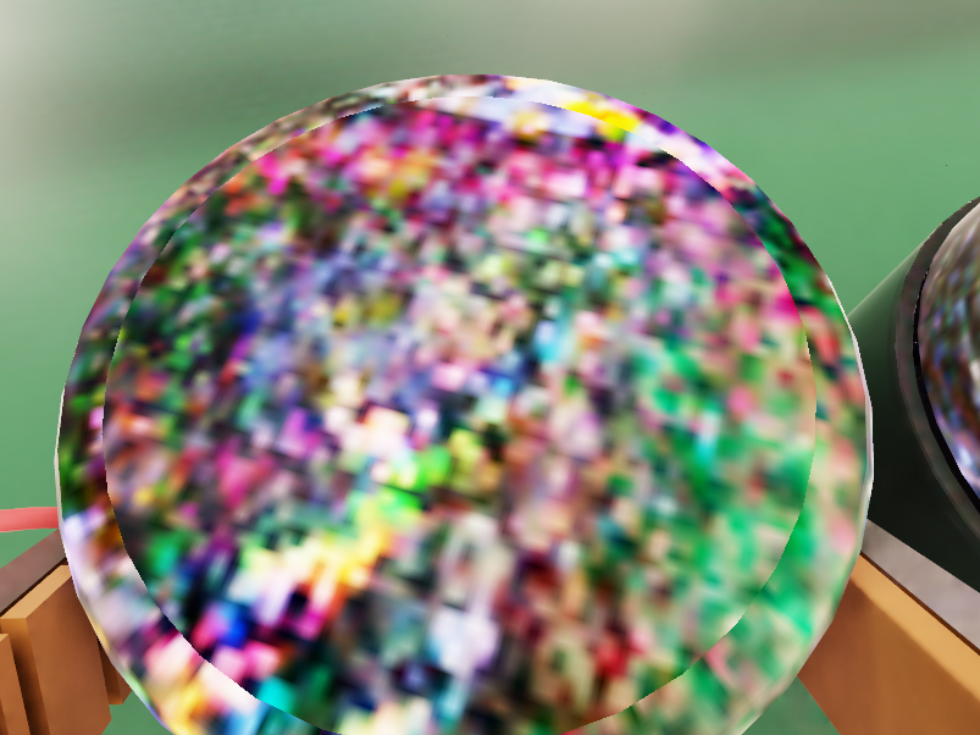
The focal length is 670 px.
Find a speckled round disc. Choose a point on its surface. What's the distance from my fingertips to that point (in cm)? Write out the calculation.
Where the fingertips would meet: at (458, 585), depth ≈ 6.9 cm
Speckled round disc: at (536, 443), depth ≈ 5.6 cm
Ahead = object depth - fingertip depth = 5.6 - 6.9 = -1.3 cm
Right of the fingertips ≈ 0.7 cm
Down from the fingertips ≈ -1.6 cm
Distance = √(ahead² + right² + down²) = √((-1.3)² + 0.7² + (-1.6)²) = 2.2 cm
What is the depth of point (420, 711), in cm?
4.8
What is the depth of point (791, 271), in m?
0.062
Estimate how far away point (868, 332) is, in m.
0.097
